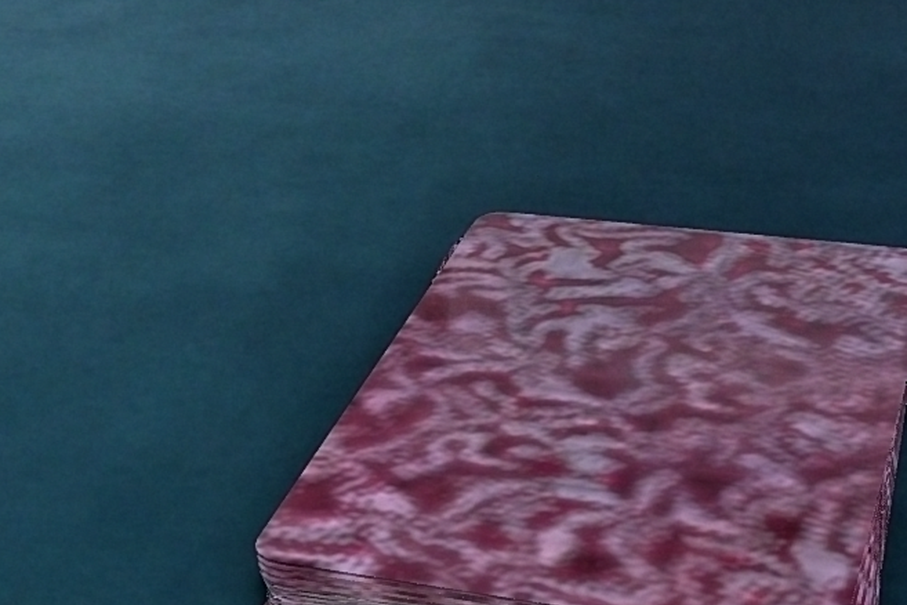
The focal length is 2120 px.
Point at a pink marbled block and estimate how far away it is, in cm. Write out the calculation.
Pixel: (536, 520)
Endpoints: (342, 415), (894, 483)
Apparent size = sqrt((894 - 342)^2 + (483 - 415)^2) = 556 px
Physical size: about 5.8 cm
Depth = focal length * physical size / apparent size = 2120 * 5.8 / 556 = 22.1 cm
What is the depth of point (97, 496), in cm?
23.3
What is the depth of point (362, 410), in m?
0.23
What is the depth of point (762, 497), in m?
0.21
